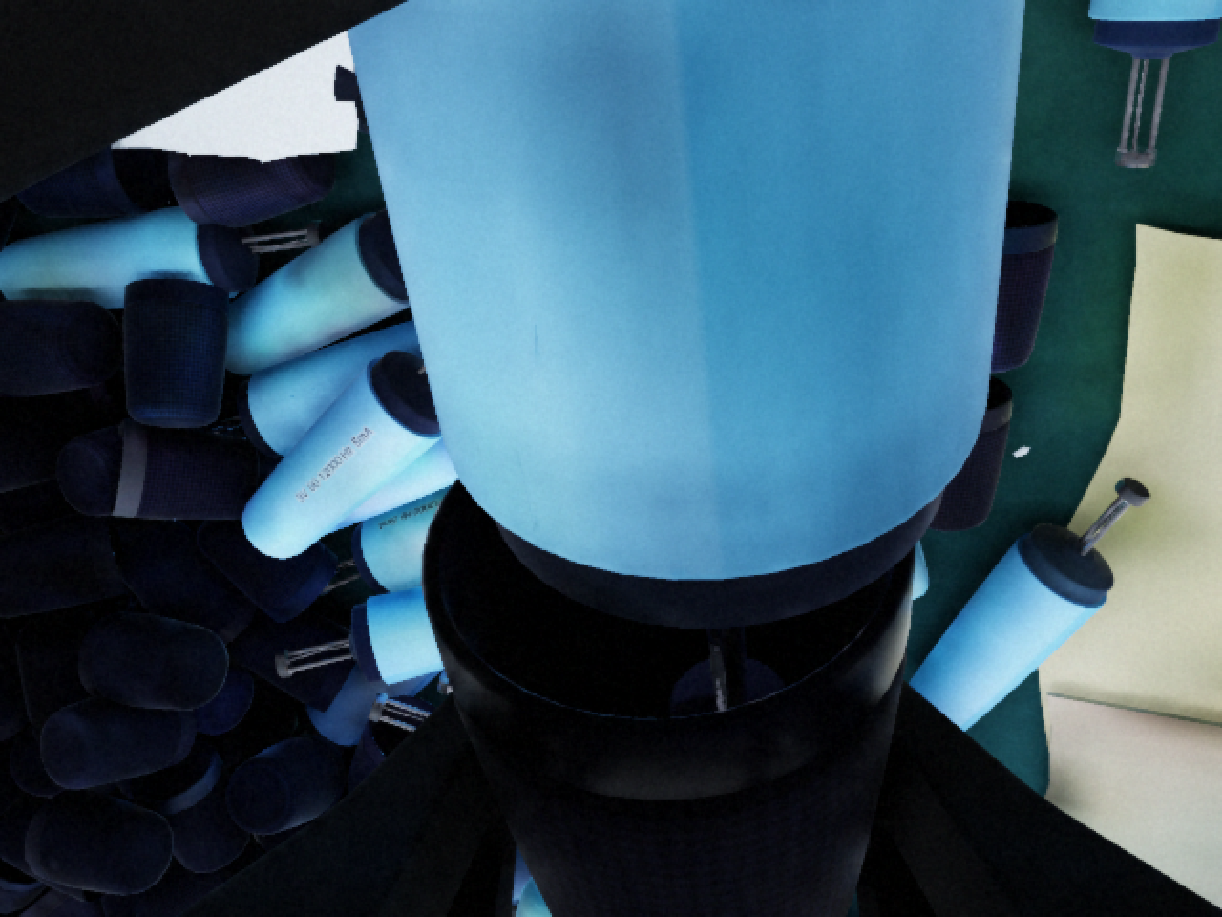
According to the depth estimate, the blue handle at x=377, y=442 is 0.380 m from the camera.
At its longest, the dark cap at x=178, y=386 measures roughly 0.053 m.
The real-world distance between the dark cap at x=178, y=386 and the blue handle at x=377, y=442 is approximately 0.075 m.
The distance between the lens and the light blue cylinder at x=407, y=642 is 0.435 m.
